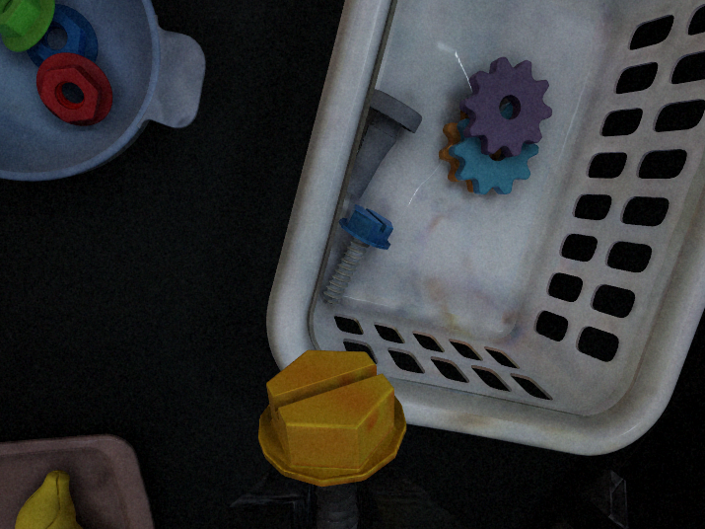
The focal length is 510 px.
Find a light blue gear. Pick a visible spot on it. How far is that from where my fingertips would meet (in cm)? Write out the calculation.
Where the fingertips would meet: at (337, 460), depth ≈ 13.3 cm
Light blue gear: at (470, 162), depth ≈ 29.6 cm
Ahead = object depth - fingertip depth = 29.6 - 13.3 = 16.3 cm
Right of the fingertips ≈ 7.5 cm
Down from the fingertips ≈ -12.4 cm
Total distance = √(ahead² + right² + down²) = √(16.3² + 7.5² + (-12.4)²) = 21.8 cm
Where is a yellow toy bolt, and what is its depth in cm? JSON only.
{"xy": [311, 415], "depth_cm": 10.2}
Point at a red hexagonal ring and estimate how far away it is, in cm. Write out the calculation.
Position in the image: (96, 105)
Edge pixels: (51, 112), (97, 66)
Apparent size = √((97 - 51)² + (112 - 66)²) = 65 px
Real size ≈ 3.3 cm
Depth = focal length × real size / apparent size = 510 × 3.3 / 65 = 25.9 cm
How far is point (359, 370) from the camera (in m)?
0.113
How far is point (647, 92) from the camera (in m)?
0.283
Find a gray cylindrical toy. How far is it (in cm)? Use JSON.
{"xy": [396, 118], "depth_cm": 27.0}
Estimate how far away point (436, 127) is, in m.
0.306
